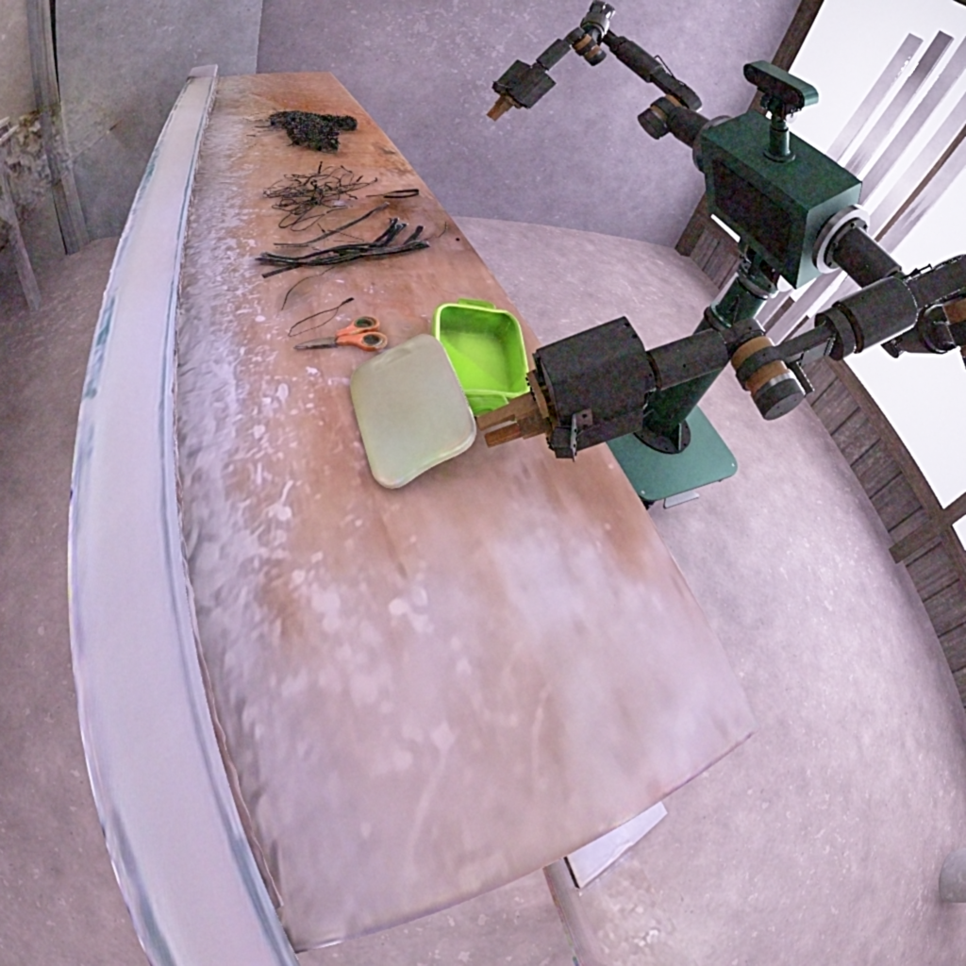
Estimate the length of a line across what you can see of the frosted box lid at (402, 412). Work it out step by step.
Actual span ≈ 11.6 cm
Endpoints: (361, 434), (460, 384)
Span in the image = sqrt((460 - 361)^2 + (434 - 384)^2) = 111 px
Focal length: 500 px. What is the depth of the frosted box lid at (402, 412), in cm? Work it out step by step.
Distance from the camera = focal length * actual span / span in the image = 500 * 11.6 / 111 = 52.3 cm
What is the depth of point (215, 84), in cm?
118.9
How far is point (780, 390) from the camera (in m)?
0.410
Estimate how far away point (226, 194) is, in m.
0.768
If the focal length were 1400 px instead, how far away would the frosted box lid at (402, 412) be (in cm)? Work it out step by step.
Distance from the camera = focal length * actual span / span in the image = 1400 * 11.6 / 111 = 146.3 cm
